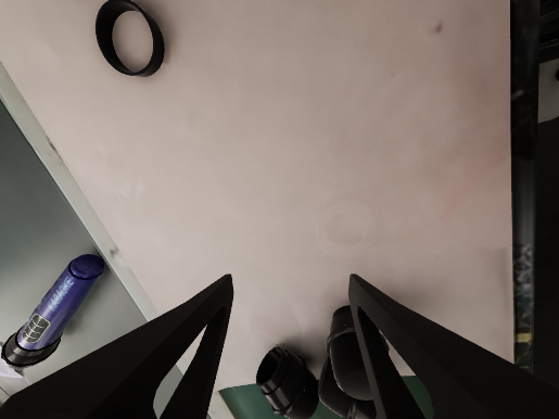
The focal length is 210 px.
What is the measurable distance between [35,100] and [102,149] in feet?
0.210

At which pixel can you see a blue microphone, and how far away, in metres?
[30,339], 0.260 metres

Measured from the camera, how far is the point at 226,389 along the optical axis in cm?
29.7

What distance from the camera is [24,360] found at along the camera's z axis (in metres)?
0.276

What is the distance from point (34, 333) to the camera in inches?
10.11

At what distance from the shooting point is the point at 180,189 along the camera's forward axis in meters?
0.190

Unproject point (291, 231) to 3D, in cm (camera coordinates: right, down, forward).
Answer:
(1.1, 1.9, 19.0)

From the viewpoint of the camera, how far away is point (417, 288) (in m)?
0.192

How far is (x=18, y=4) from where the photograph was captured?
153 mm

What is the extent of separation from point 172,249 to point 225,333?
143mm

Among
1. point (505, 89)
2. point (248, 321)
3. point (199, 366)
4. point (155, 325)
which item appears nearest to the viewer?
point (155, 325)

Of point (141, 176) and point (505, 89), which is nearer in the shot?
point (505, 89)

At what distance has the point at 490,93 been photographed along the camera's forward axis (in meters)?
0.130

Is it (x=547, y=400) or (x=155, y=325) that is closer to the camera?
(x=547, y=400)

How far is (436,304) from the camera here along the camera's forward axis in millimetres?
195

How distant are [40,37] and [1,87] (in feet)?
0.216

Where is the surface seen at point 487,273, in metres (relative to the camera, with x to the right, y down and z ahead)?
(0.172, 0.052, 0.176)

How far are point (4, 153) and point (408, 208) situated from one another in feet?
1.266
